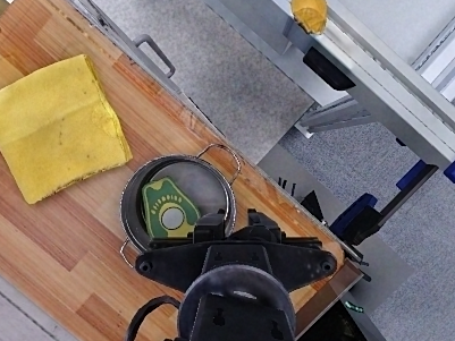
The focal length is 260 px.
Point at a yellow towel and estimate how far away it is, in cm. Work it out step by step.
Pixel: (45, 124)
Endpoints: (30, 73), (79, 181)
Size in the image = √((79 - 30)² + (181 - 73)²) = 119 px
True size ≈ 10.6 cm
Depth = focal length × true size / size in the image = 260 × 10.6 / 119 = 23.2 cm
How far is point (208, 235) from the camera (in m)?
0.144
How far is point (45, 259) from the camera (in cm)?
25.9
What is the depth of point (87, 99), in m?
0.239
